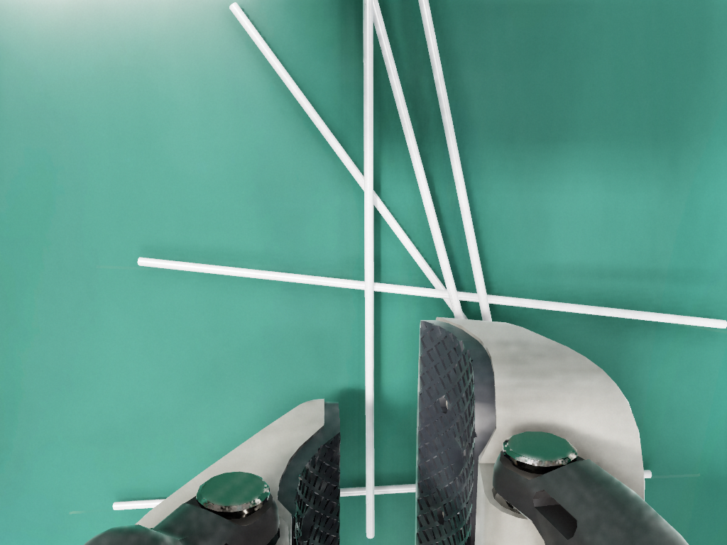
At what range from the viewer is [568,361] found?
9.2cm

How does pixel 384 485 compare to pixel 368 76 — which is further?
pixel 384 485

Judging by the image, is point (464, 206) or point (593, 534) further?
point (464, 206)

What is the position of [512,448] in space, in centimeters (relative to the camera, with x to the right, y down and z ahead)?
(1.6, 1.9, 7.8)

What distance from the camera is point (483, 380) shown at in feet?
0.296

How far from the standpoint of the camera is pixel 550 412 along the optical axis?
0.088 m

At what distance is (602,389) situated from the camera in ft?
0.292

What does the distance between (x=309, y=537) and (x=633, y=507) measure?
5.5cm

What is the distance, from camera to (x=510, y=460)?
79 millimetres

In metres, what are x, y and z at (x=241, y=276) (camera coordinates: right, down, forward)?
(-0.022, 0.001, 0.130)

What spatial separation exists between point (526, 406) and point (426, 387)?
0.074 ft

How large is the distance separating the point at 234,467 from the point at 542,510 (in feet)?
0.152

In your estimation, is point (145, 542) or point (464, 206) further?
point (464, 206)

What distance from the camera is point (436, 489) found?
0.109 m

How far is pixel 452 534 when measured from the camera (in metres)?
0.105

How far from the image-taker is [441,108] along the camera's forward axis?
0.121m

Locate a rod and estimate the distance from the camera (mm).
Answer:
(368,304), 129 mm
